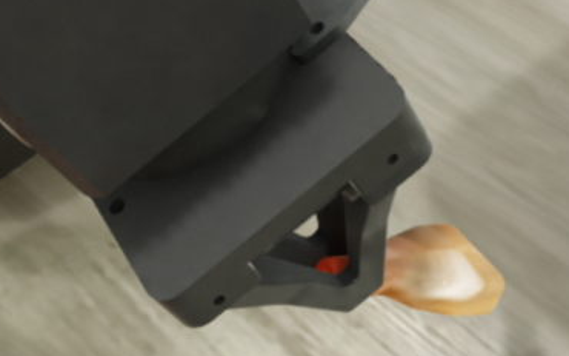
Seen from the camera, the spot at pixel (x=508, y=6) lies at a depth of 724 mm.
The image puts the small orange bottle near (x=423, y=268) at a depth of 314 mm.
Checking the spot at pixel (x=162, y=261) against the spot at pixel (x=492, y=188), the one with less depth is the spot at pixel (x=162, y=261).
